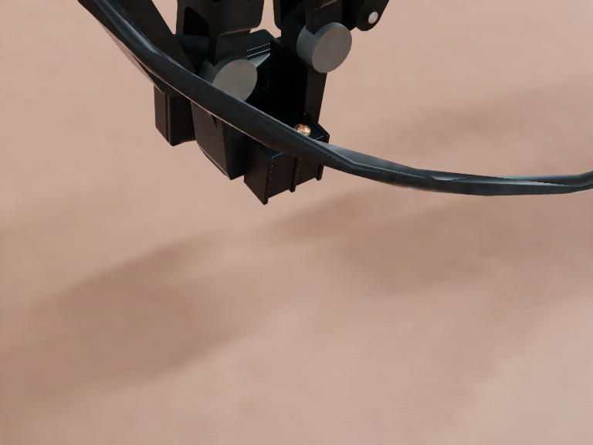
Input: Camera-to-surface at (45,310) range (metres)? A rough figure will do. Just the number.
Output: 0.31
Input: Between the surface at (45,310) and the surface at (442,147), what's the distance (metres)? A rough figure will do. Just the number.
Output: 0.22
Input: What distance separates the surface at (513,395) from the camera (metres)? A rough figure will do. Just the number.
Output: 0.29
Input: Which sits further from the lens, the surface at (29,164) or the surface at (288,356)?
Output: surface at (29,164)
Input: Estimate, in the real 3D scene, the distance from the surface at (29,164) to the surface at (288,356). I need it in metres. A rough figure will do. Just the number.
Output: 0.17
Input: How far back from the lens is the surface at (78,255) (metres)? A rough figure will do. Just the number.
Output: 0.33
Input: Tell me the distance from the viewpoint to the surface at (58,280). I need it in metres. A rough figure will do. Just the number.
Output: 0.32
